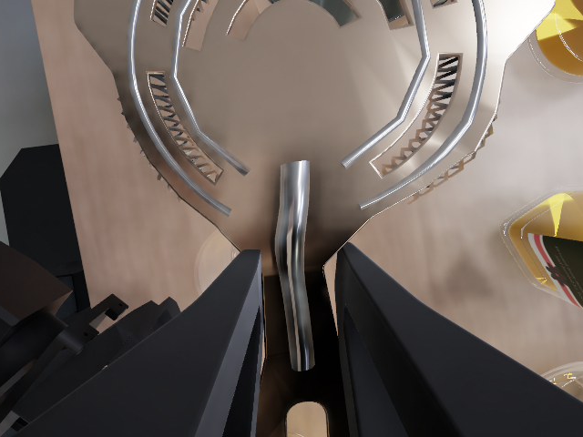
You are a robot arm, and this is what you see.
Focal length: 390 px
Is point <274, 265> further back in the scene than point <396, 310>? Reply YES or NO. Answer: YES
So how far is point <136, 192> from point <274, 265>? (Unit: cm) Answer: About 25.2 cm
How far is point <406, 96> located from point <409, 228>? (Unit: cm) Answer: About 23.7 cm
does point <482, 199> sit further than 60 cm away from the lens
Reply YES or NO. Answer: NO
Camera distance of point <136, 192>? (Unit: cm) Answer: About 30.4 cm
